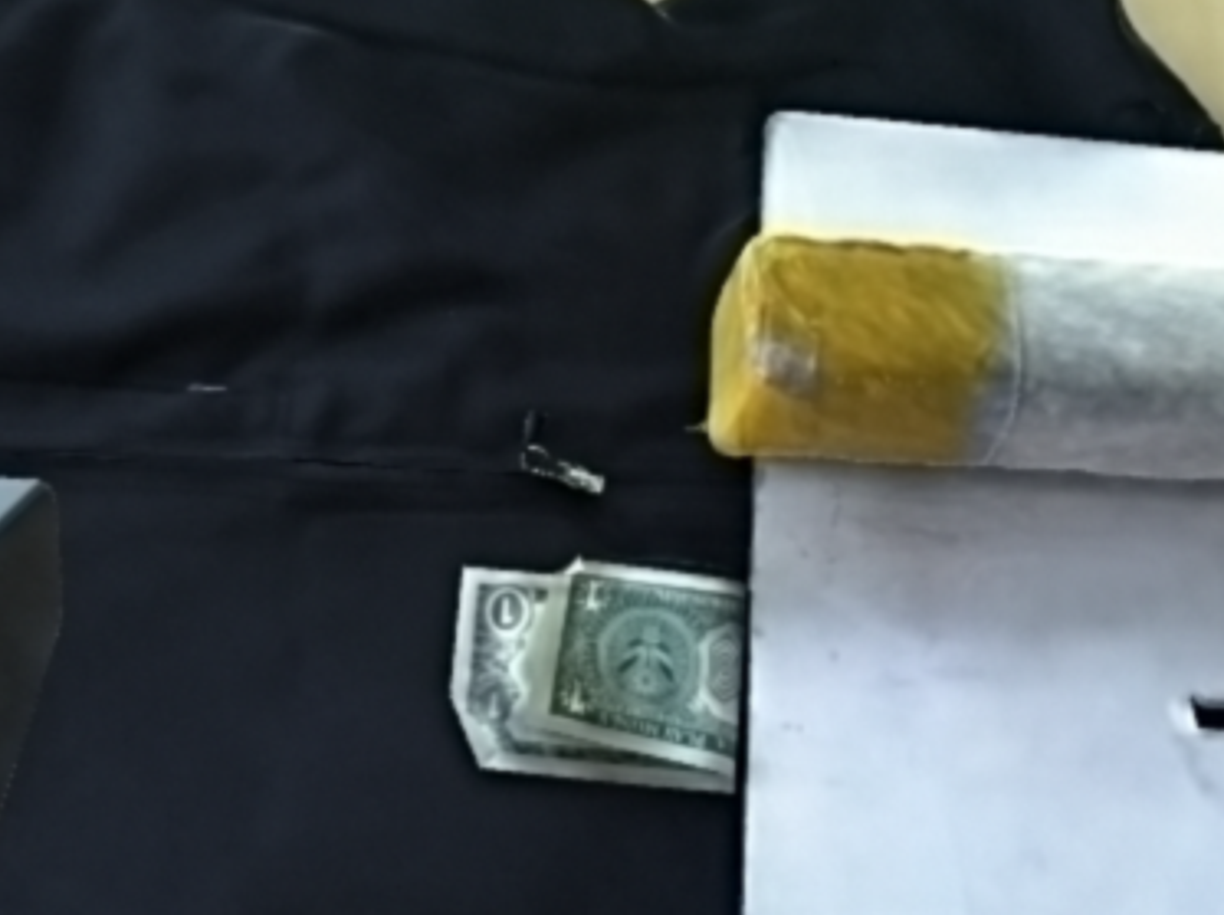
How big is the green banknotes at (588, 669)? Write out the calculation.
Actual size ≈ 8.7 cm
Edge pixels: (453, 656), (740, 684)
Size in the image = √((740 - 453)² + (684 - 656)²) = 288 px
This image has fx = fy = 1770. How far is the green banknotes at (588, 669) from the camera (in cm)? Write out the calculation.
Distance from the camera = focal length × actual size / size in the image = 1770 × 8.7 / 288 = 53.5 cm
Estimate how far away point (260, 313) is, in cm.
59.9
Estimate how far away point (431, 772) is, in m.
0.522
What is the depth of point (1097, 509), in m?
0.570
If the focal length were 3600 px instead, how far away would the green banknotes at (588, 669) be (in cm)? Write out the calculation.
Distance from the camera = focal length × actual size / size in the image = 3600 × 8.7 / 288 = 108.7 cm
